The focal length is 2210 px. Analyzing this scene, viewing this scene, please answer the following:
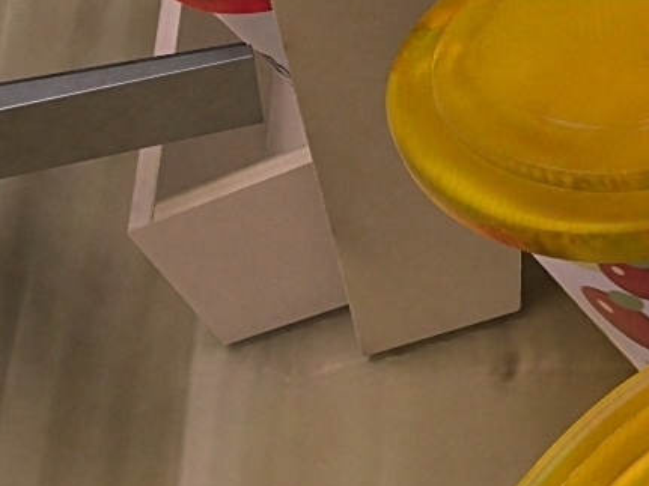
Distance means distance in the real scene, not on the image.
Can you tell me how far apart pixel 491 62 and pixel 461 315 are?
124mm

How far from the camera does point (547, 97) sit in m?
0.400

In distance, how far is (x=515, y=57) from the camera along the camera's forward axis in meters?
0.411

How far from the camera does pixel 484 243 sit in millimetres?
507

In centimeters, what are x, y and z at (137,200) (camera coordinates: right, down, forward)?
(-4.5, -1.0, 53.9)

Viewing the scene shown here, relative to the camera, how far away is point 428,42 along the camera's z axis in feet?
1.434

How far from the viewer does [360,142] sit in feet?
1.589

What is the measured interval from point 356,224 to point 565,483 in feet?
0.535

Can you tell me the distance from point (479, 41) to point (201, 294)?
15.2 cm

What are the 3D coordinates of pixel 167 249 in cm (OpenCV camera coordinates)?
(-3.8, 0.1, 53.7)

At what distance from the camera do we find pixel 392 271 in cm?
51.6

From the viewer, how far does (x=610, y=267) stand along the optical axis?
1.323 ft

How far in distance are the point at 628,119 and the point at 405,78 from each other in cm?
6.1

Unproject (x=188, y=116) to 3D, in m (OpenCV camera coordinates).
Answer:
(-0.032, -0.030, 0.517)

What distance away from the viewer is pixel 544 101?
1.311ft

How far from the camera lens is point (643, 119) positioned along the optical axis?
0.383 m
